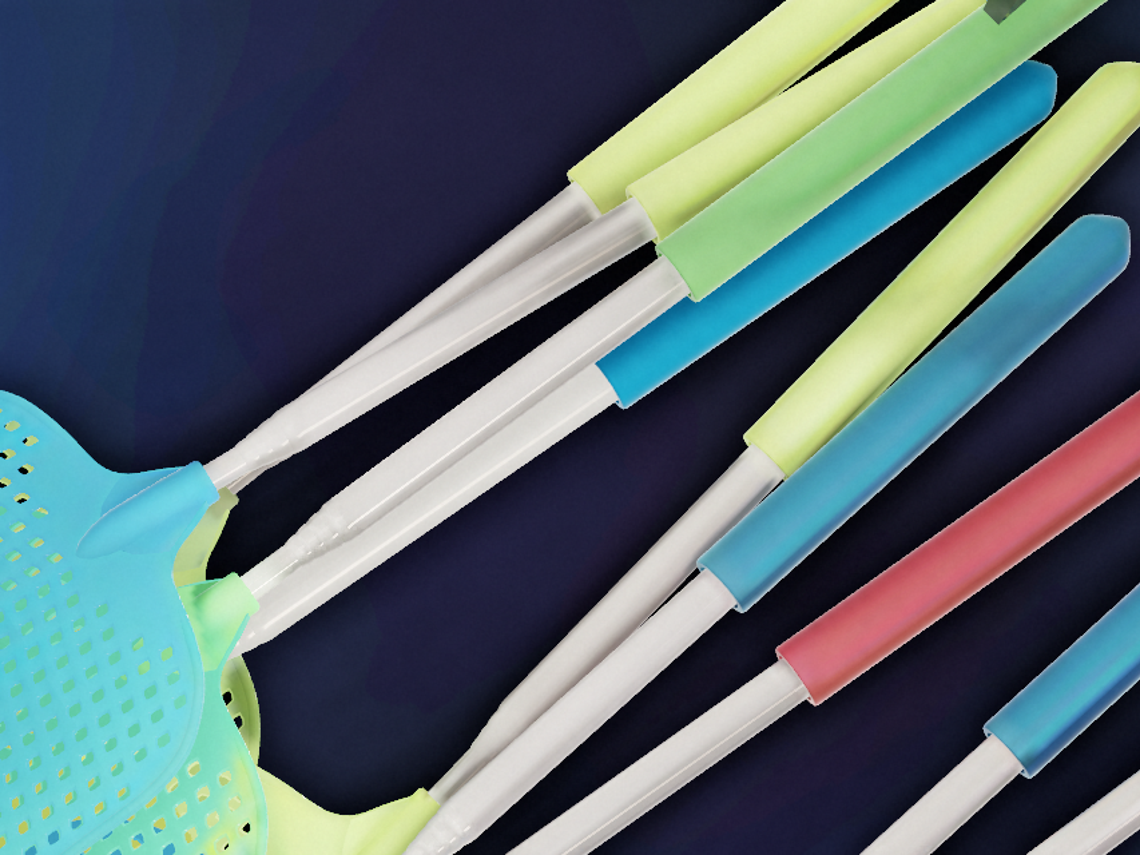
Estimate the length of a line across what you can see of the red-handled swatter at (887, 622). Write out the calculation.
Physical size ~ 1.2 cm
Endpoints: (862, 586), (903, 644)
Apparent size = sqrt((903 - 862)**2 + (644 - 586)**2) = 71 px
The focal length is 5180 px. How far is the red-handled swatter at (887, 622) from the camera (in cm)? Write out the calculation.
Depth = focal length * physical size / apparent size = 5180 * 1.2 / 71 = 87.5 cm
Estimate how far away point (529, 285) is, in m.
0.877
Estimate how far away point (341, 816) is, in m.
0.874
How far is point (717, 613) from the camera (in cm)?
87.2
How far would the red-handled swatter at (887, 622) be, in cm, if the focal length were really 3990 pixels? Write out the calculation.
Depth = focal length * physical size / apparent size = 3990 * 1.2 / 71 = 67.4 cm
